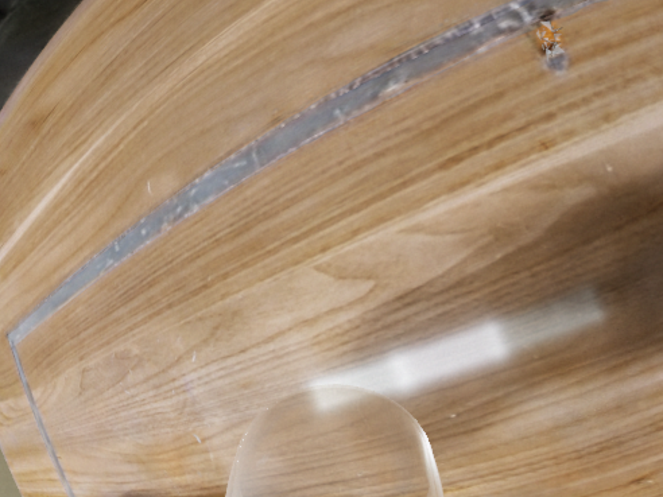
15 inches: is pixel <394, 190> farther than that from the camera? No
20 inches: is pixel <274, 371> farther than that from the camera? No
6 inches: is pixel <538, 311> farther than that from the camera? Yes
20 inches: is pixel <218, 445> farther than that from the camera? No
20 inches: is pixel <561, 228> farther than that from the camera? No
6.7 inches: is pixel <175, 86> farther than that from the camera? Yes
